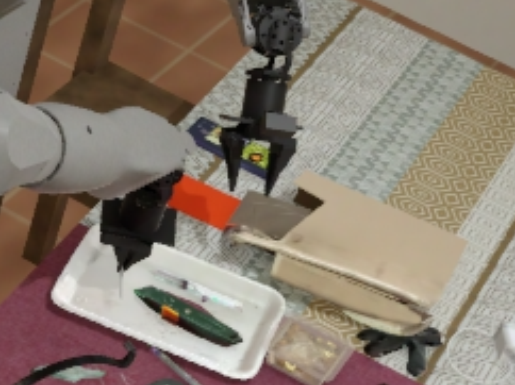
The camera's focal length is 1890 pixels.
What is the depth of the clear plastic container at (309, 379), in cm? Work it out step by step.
Actual size ≈ 10.7 cm
Opposite edges: (270, 331), (340, 369)
Apparent size = √((340 − 270)² + (369 − 331)²) = 80 px
Depth = focal length × actual size / apparent size = 1890 × 10.7 / 80 = 252.8 cm
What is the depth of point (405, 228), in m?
2.787
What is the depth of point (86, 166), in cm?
218.3
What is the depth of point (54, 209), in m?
3.742
